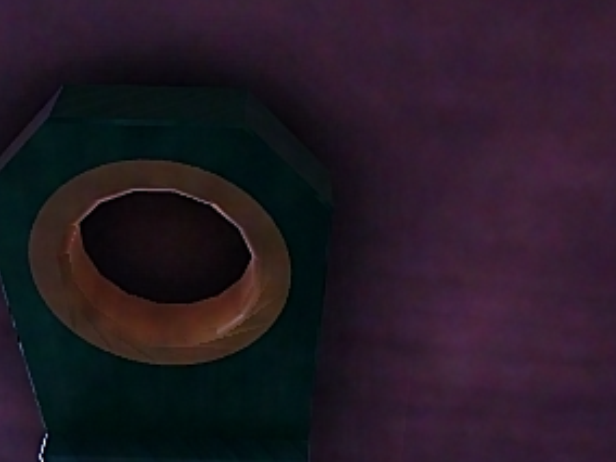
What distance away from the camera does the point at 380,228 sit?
0.229ft

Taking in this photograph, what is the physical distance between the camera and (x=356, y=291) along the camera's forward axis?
7.4 cm

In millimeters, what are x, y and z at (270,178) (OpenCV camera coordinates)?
(-3, -4, 55)

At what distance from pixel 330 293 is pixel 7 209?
0.108 feet

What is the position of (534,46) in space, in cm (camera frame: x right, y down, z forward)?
(1.8, -1.4, 6.0)

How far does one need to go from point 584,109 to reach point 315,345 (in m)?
0.030

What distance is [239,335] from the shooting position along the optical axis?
0.211ft

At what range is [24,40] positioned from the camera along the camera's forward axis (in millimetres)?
58

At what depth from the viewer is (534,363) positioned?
8.1 cm

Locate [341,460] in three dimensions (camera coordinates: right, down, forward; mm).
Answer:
(4, 30, 91)

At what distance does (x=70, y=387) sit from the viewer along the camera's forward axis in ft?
0.222

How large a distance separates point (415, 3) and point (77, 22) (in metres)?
0.026

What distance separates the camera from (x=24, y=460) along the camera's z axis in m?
0.089

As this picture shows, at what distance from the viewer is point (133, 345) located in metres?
0.065

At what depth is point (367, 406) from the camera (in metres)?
0.085

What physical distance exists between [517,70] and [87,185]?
3.5cm
